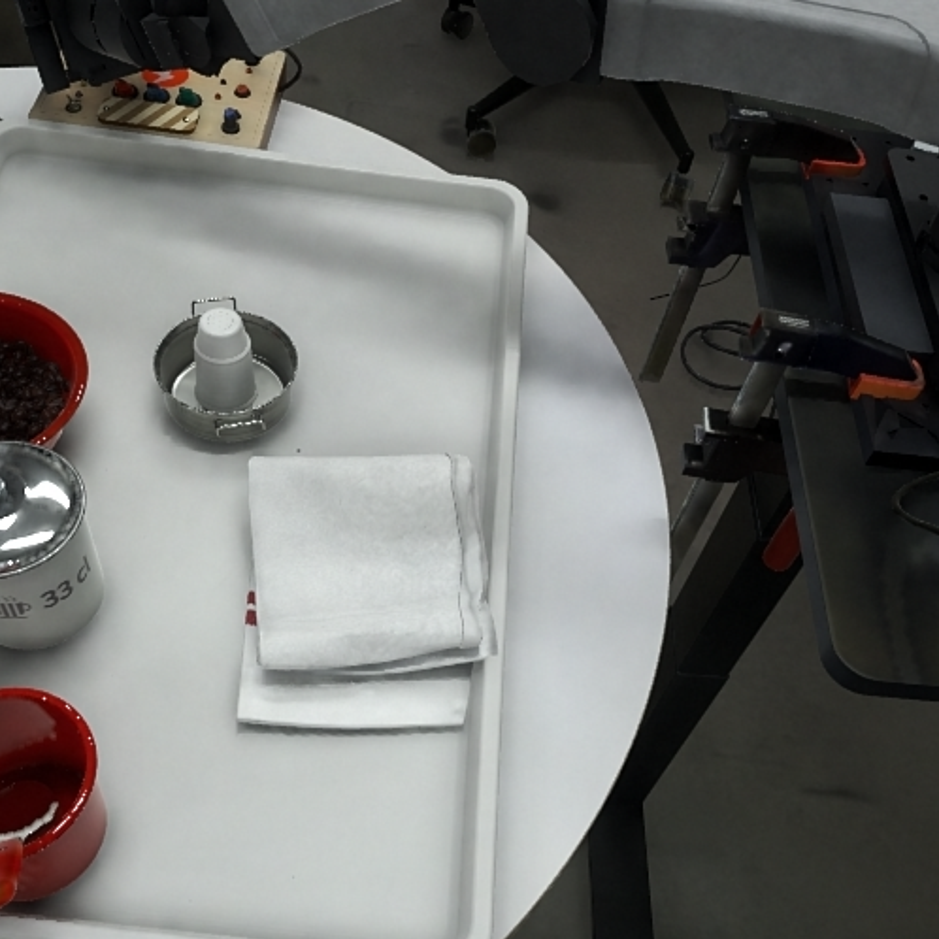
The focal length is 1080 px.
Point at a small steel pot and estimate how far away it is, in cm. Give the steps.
Position in the image: (166, 364)
Edges: (164, 334), (286, 412)
Apparent span = √((286 - 164)² + (412 - 334)²) = 145 px
True span ≈ 10.2 cm
Depth = focal length × true span / apparent span = 1080 × 10.2 / 145 = 76.0 cm
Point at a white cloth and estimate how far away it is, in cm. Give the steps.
Position in the image: (317, 623)
Edges: (366, 456), (366, 727)
Apparent span = 727 - 456 = 271 px
True span ≈ 16.8 cm
Depth = focal length × true span / apparent span = 1080 × 16.8 / 271 = 67.0 cm
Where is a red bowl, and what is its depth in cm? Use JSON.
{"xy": [0, 317], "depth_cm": 74.9}
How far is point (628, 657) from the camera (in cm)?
69.8
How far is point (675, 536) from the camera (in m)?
0.765
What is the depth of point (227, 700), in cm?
64.8
